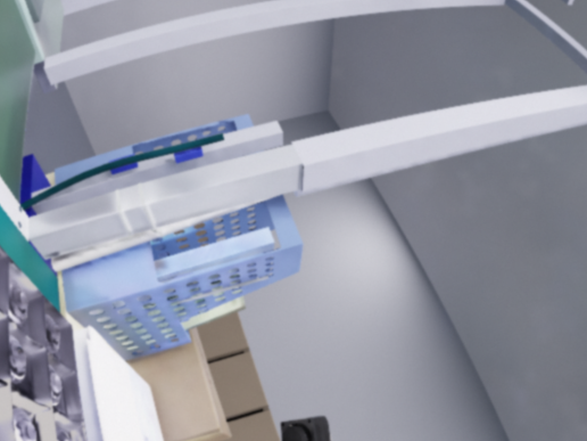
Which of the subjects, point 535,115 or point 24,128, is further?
point 535,115

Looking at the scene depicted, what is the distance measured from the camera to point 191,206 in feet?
1.68

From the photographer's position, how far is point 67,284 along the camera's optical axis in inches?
20.61

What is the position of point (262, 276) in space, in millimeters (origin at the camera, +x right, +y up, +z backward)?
(-43, -76, -611)

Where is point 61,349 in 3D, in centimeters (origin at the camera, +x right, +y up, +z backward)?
(-22.9, -12.6, -39.3)

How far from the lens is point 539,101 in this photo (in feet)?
1.99

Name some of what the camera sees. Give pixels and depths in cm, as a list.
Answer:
- grey frame post (63,237): 47.5 cm
- blue plastic basket (102,287): 52.4 cm
- white paper sheets (105,368): 47.2 cm

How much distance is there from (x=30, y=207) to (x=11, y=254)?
11.4 centimetres

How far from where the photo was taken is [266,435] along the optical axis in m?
1.67

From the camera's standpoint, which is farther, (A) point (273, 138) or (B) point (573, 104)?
(B) point (573, 104)

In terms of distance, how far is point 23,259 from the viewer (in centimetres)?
42.3

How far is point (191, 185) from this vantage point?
1.630 ft

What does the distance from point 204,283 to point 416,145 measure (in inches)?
12.79

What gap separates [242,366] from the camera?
1.85 m

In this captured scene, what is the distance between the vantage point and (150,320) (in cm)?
61.1

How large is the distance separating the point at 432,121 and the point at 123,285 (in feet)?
1.47

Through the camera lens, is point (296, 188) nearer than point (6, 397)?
No

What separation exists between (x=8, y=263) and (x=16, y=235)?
14.2cm
